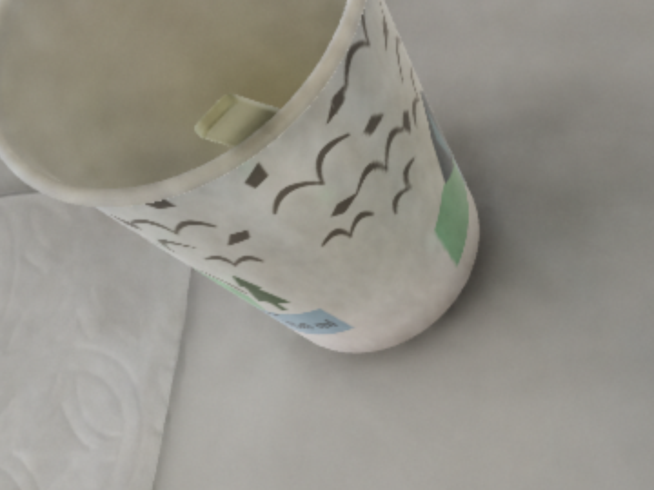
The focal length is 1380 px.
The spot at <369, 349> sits 14.1 inches from the camera.
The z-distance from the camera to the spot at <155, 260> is 15.7 inches.
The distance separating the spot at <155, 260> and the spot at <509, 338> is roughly 4.4 inches.
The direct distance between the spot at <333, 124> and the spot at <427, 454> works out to 4.2 inches.
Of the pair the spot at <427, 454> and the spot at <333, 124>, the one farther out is the spot at <427, 454>.
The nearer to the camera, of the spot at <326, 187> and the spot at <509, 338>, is the spot at <326, 187>.
